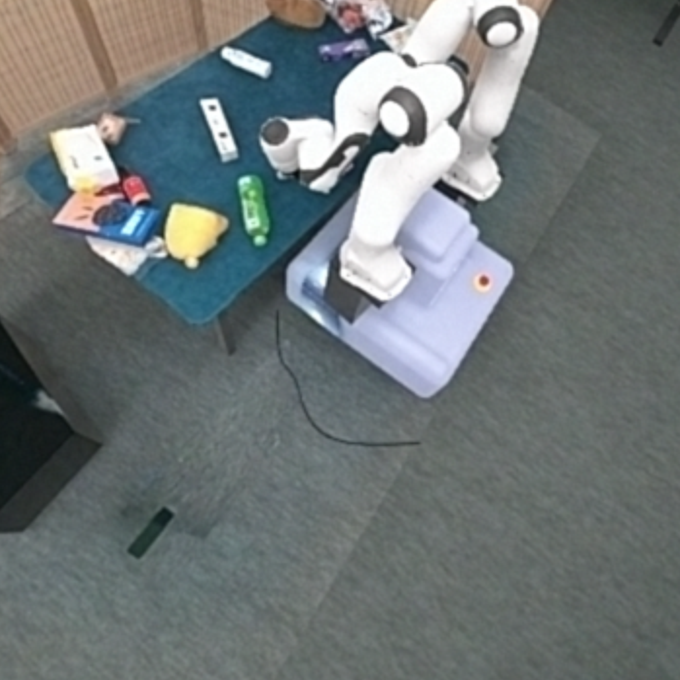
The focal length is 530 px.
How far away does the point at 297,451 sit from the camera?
2.179 m

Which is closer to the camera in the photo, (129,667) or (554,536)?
(129,667)

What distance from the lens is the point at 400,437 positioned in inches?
87.54

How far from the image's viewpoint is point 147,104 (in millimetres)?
1684

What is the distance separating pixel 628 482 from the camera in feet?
7.376

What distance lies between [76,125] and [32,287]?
0.803m

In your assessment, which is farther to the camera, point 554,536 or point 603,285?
point 603,285

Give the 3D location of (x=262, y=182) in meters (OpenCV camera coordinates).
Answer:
(-0.237, -0.501, 1.641)

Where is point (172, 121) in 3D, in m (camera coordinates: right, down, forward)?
(-0.527, -0.704, 1.674)

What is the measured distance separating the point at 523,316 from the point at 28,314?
204.5cm

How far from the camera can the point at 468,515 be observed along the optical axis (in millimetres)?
2164

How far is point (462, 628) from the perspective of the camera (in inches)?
81.17

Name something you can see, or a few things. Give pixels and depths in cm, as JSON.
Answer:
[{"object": "yellow plush toy", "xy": [189, 223], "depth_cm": 149.0}, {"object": "white tissue pack", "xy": [82, 160], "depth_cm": 151.2}]

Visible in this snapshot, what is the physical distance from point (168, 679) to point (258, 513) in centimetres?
49.7

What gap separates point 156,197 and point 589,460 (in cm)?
195.9

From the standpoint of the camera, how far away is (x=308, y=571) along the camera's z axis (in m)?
2.074

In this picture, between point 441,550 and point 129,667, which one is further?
point 441,550

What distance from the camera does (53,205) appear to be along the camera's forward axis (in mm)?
1560
